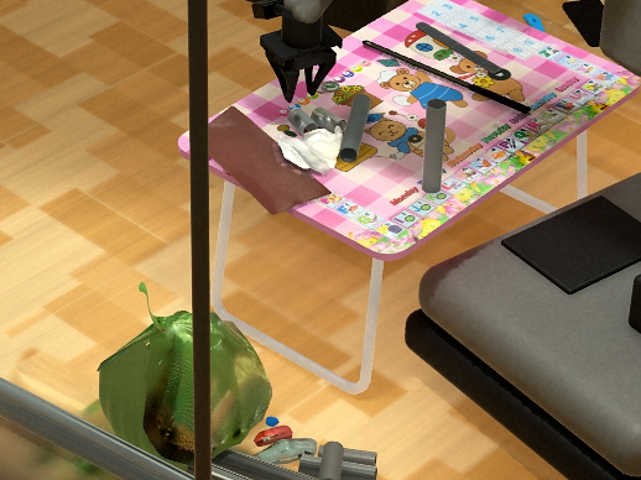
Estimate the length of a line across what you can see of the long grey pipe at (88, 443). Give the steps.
Actual size ≈ 4.8 cm
Opposite edges: (81, 458), (98, 426)
Size in pixels = √((98 - 81)² + (458 - 426)²) = 36 px
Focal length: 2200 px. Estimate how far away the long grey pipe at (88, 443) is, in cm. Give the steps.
Distance from the camera = focal length · actual size / size in pixels = 2200 · 4.8 / 36 = 293.3 cm
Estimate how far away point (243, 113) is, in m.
3.200
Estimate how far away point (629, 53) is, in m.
2.811
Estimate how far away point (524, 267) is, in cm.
312.0
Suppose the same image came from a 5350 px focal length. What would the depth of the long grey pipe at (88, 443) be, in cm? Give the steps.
Distance from the camera = focal length · actual size / size in pixels = 5350 · 4.8 / 36 = 713.3 cm
